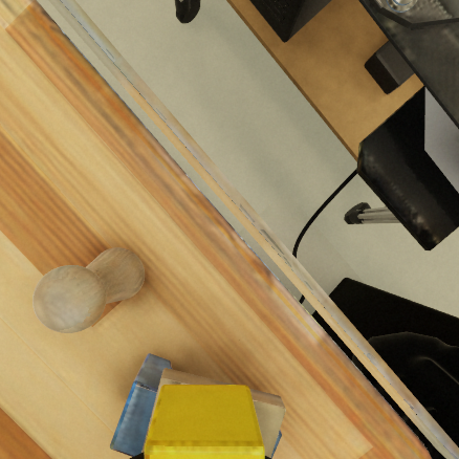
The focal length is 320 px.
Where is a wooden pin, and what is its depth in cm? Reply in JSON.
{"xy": [67, 309], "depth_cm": 8.4}
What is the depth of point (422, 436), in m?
0.280
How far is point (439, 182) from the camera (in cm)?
15.9
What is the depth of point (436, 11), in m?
0.107
